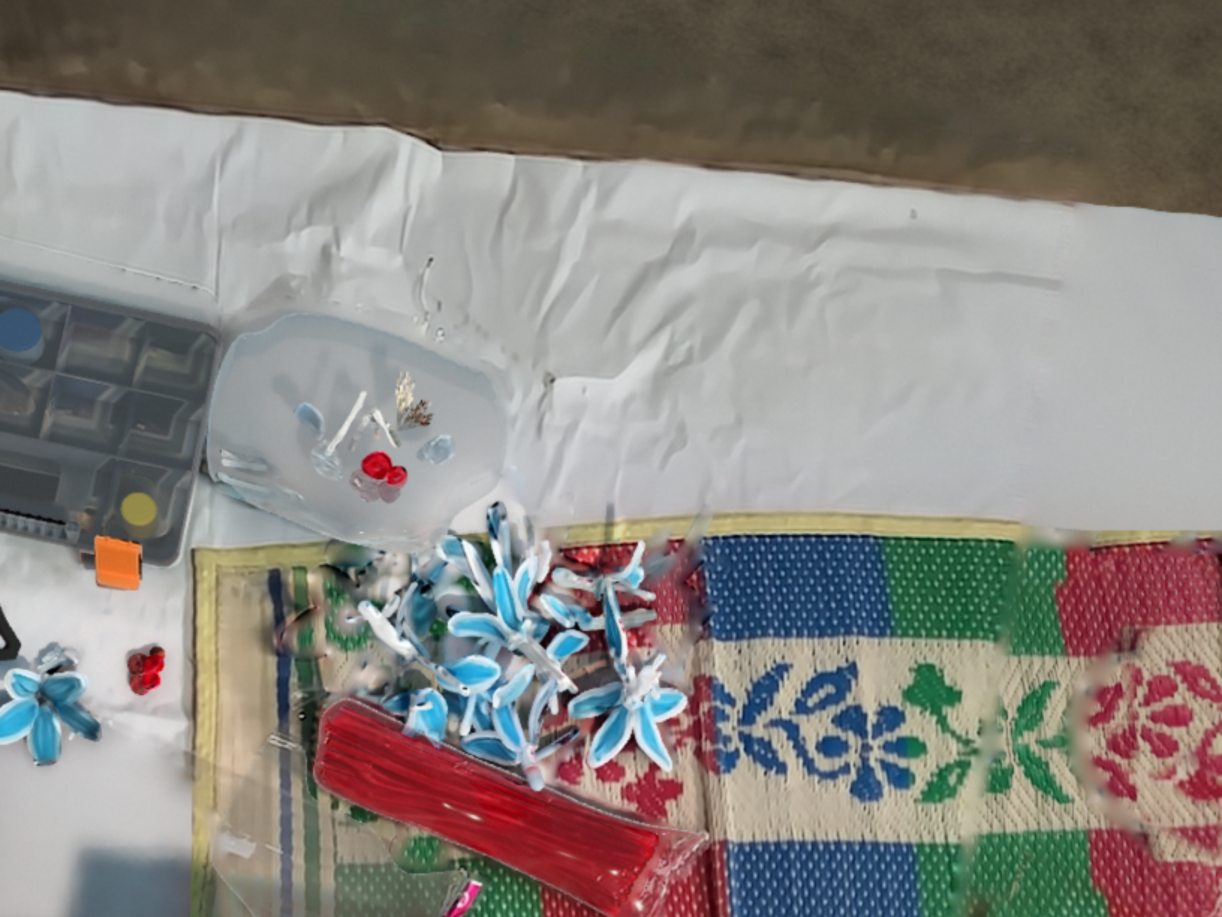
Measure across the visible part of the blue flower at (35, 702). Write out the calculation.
Real span ≈ 8.4 cm
Opposite edges: (19, 668), (61, 755)
Span in the image = √((61 − 19)² + (755 − 668)²) = 97 px
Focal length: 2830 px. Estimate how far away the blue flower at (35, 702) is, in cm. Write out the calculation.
Depth = focal length × real span / span in the image = 2830 × 8.4 / 97 = 245.1 cm
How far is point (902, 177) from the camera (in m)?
2.732
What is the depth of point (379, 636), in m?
2.424
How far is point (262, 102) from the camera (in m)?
2.754
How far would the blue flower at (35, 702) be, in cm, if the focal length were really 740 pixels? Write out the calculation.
Depth = focal length × real span / span in the image = 740 × 8.4 / 97 = 64.1 cm
